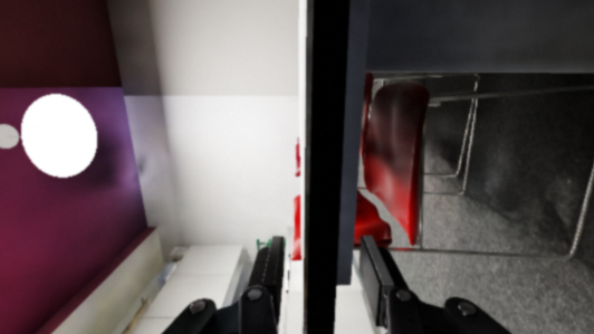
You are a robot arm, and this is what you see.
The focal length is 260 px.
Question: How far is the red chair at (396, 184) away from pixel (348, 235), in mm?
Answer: about 595 mm

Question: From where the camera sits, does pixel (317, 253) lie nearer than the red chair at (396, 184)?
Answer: yes

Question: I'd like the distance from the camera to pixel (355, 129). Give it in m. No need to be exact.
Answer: about 0.27 m

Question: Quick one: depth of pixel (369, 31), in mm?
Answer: about 239 mm

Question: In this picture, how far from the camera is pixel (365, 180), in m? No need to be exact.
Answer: about 1.10 m

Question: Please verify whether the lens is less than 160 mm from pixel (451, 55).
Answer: no

